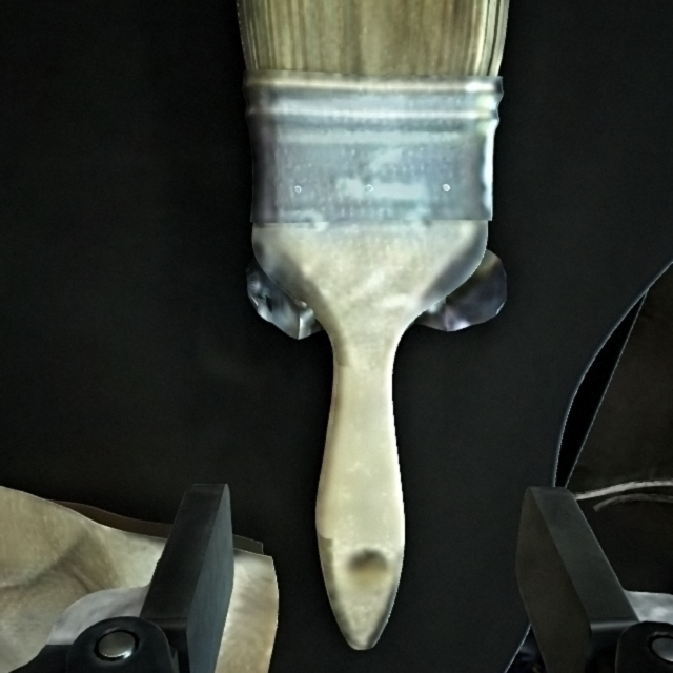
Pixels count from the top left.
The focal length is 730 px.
vertical offset, wrist-cam image, gripper line to the paint brush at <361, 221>
Answer: 4.8 cm up
distance left right from fingers to the spot at <274, 213>?
Answer: 2.1 cm left
up or down in the cam view to aim at the spot at <121, 564>
Answer: Down
Is the spot at <436, 90> inside 4 cm of the manipulator's finger tips? (Y/N)
Answer: N
Sideways, where's the spot at <121, 564> compared to the fingertips?
Answer: 6.2 cm left
How far does the hand have to reach forward to get level with the paint brush?
Answer: 5.1 cm
How far is the spot at <274, 213> from the tool's pointing line, up or down, in the wrist camera image?
Answer: 5.0 cm up
